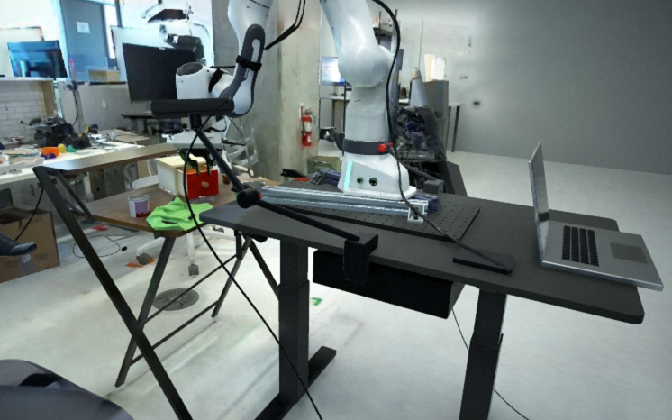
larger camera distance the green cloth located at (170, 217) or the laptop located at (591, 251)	green cloth
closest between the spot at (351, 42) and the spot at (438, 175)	spot at (351, 42)
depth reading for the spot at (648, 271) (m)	0.861
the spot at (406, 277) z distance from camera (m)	1.023
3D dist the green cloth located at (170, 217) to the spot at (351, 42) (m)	0.708
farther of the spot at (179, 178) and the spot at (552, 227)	spot at (179, 178)
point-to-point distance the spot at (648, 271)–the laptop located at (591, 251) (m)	0.114
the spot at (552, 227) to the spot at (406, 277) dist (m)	0.405
